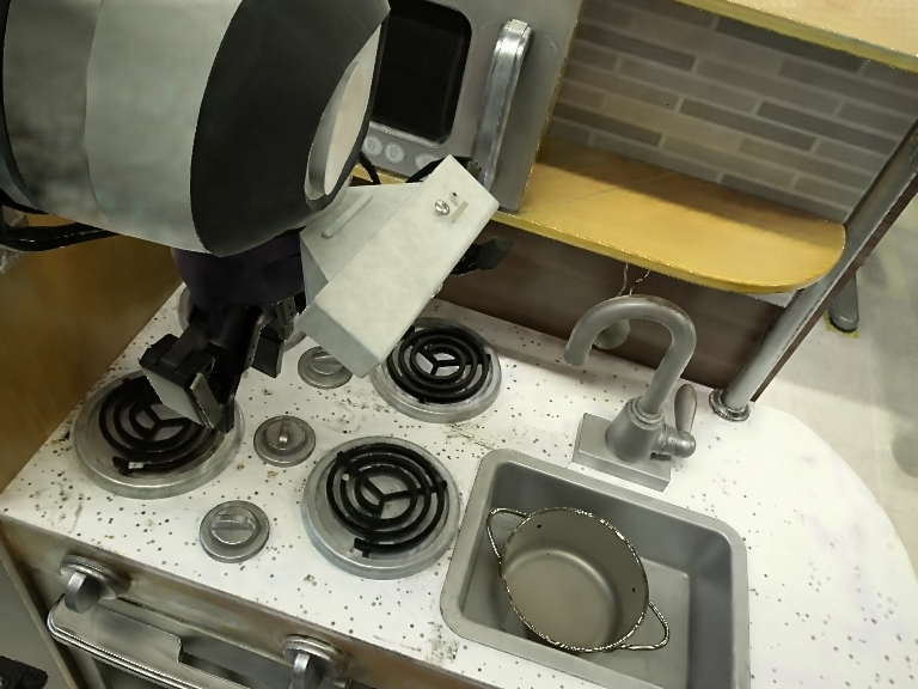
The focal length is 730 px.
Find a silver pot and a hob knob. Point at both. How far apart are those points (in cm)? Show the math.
Silver pot: at (576, 567), depth ≈ 69.5 cm
Hob knob: at (230, 534), depth ≈ 57.0 cm
Difference across the image ≈ 29.7 cm
Depth difference = 69.5 − 57.0 = 12.5 cm
Distance = √(difference across the image² + depth difference²) = √(29.7² + 12.5²) = 32.2 cm
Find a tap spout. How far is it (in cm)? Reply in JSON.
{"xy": [681, 351], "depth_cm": 59.8}
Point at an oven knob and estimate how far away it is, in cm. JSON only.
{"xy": [84, 590], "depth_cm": 57.4}
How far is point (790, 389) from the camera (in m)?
1.678
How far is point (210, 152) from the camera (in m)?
0.172
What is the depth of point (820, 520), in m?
0.706
